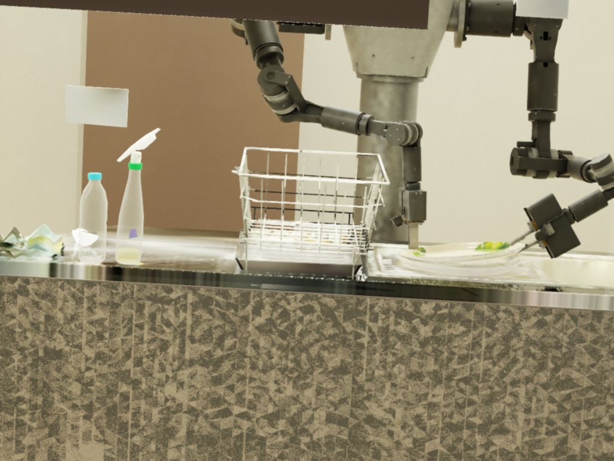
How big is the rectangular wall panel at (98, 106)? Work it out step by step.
Actual size: about 14.2 cm
Opposite edges: (66, 104), (127, 108)
Apparent size = sqrt((127 - 66)^2 + (108 - 104)^2) = 61 px
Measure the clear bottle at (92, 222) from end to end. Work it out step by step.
Actual size: about 19.6 cm
Opposite edges: (91, 263), (94, 180)
Apparent size = sqrt((94 - 91)^2 + (263 - 180)^2) = 83 px
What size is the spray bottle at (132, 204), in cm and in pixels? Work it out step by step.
Actual size: about 22.3 cm
Opposite edges: (127, 264), (135, 169)
Apparent size = sqrt((135 - 127)^2 + (264 - 169)^2) = 95 px
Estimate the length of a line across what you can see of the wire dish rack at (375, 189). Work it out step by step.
Actual size: about 32.7 cm
Opposite edges: (242, 210), (375, 217)
Apparent size = sqrt((375 - 242)^2 + (217 - 210)^2) = 133 px
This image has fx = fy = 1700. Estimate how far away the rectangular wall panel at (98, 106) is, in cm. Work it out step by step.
Depth = focal length * actual size / apparent size = 1700 * 14.2 / 61 = 395.7 cm
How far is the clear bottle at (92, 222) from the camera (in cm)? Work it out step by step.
Depth = focal length * actual size / apparent size = 1700 * 19.6 / 83 = 401.4 cm
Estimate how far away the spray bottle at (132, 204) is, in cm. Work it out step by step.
Depth = focal length * actual size / apparent size = 1700 * 22.3 / 95 = 399.1 cm
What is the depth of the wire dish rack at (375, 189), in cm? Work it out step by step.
Depth = focal length * actual size / apparent size = 1700 * 32.7 / 133 = 418.0 cm
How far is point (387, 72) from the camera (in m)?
4.548
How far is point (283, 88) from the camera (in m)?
4.287
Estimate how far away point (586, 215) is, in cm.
420.8
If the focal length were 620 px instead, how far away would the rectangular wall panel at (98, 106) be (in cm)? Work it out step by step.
Depth = focal length * actual size / apparent size = 620 * 14.2 / 61 = 144.3 cm
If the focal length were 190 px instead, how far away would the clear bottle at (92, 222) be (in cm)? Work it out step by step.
Depth = focal length * actual size / apparent size = 190 * 19.6 / 83 = 44.9 cm
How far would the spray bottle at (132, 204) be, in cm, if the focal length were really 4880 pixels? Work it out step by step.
Depth = focal length * actual size / apparent size = 4880 * 22.3 / 95 = 1145.5 cm
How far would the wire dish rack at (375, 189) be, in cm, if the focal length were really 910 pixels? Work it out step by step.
Depth = focal length * actual size / apparent size = 910 * 32.7 / 133 = 223.7 cm
